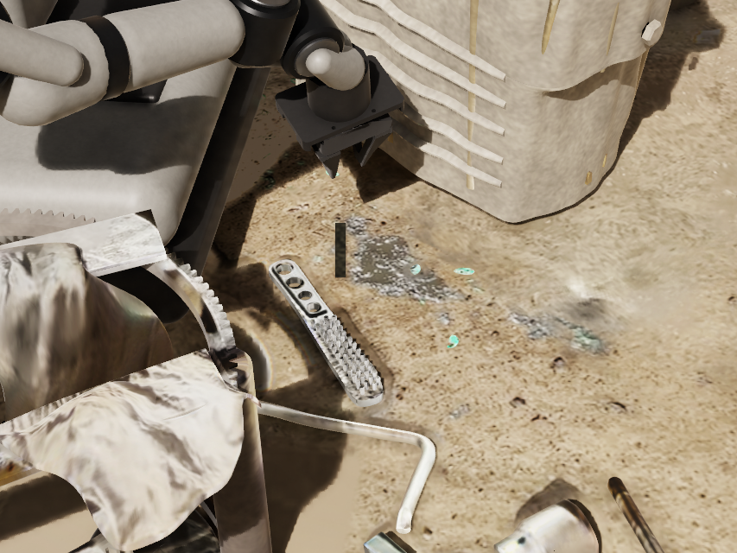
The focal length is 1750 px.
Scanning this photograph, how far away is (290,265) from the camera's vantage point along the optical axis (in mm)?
1722

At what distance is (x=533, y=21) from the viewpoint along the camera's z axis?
5.035 ft

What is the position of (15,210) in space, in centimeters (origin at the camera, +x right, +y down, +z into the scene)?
(-28.5, -5.3, 141.0)

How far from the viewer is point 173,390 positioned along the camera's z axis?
1222 millimetres

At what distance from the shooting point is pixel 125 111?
5.243 ft

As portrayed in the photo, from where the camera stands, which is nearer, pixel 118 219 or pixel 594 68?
pixel 118 219

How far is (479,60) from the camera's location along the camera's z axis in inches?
63.27

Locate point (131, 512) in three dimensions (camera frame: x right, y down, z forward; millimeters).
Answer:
(-155, 155, 1143)

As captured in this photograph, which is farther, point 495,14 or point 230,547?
point 495,14

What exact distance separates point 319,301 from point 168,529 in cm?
56.9

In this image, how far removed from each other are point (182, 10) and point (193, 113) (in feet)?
0.849

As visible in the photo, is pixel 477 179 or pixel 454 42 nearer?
pixel 454 42

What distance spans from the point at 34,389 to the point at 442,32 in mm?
542

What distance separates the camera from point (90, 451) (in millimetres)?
1171

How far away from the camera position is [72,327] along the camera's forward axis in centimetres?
132.7

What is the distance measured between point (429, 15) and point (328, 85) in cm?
16.2

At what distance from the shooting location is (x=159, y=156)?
5.090 ft
